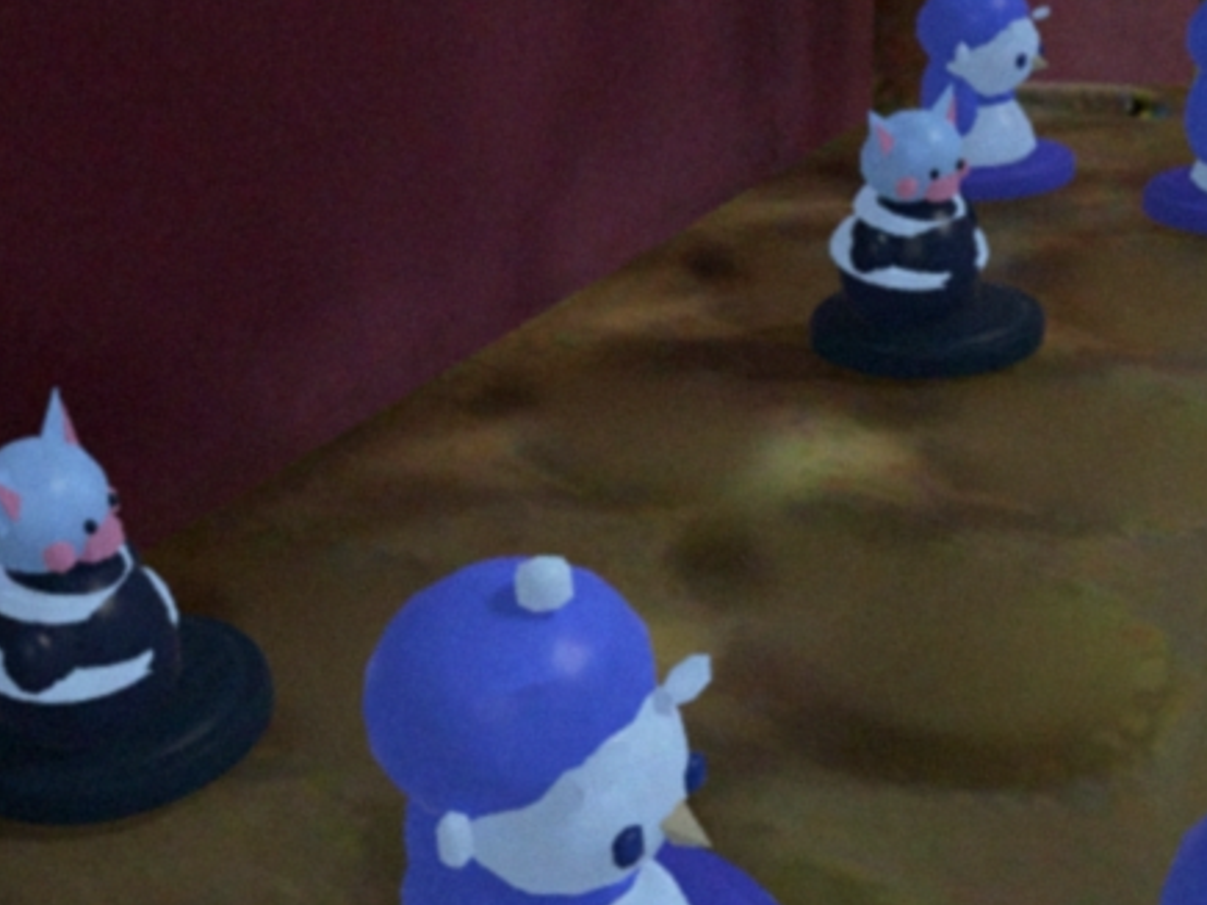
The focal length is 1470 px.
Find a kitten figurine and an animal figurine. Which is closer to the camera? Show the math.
Kitten figurine: pixel (923, 250), depth ~ 27.6 cm
Animal figurine: pixel (538, 779), depth ~ 12.3 cm
Comparison: 12.3 < 27.6
Closer: animal figurine
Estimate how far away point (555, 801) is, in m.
0.124
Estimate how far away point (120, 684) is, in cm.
18.8
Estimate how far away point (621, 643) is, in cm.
12.8
